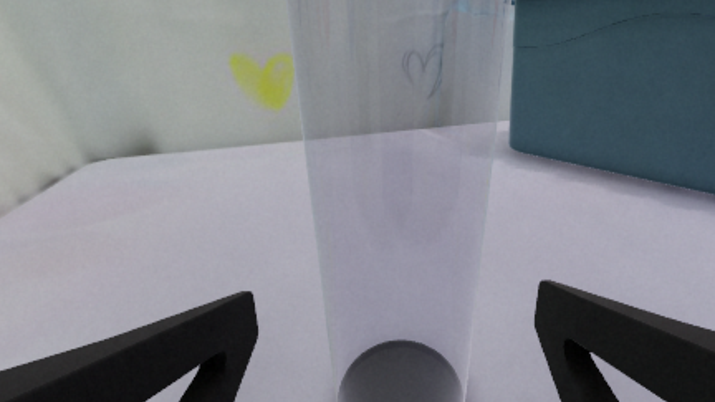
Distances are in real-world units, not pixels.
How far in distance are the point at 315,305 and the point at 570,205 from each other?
0.722 feet

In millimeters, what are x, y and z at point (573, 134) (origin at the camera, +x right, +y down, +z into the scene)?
(243, -74, 309)

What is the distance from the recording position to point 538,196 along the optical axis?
0.857ft

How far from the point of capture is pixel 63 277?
0.694 feet

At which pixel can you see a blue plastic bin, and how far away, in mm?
(647,95), 245 mm

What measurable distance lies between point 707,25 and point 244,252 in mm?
391

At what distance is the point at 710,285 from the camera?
0.15 metres

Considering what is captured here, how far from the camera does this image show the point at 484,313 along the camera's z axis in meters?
0.15

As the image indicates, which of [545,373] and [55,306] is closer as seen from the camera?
[545,373]

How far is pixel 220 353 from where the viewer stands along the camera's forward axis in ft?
0.25

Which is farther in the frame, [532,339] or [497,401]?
[532,339]

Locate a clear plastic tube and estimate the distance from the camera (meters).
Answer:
[416,0], 0.043 meters

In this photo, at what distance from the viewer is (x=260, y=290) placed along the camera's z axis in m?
0.18

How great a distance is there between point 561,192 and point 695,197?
0.12m

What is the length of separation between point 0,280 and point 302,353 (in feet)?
0.63

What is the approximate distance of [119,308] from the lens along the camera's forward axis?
0.18 m

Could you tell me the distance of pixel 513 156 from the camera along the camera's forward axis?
367mm

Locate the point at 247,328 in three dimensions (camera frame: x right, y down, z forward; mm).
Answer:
(-26, 32, 85)

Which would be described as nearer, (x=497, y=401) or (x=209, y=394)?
(x=209, y=394)
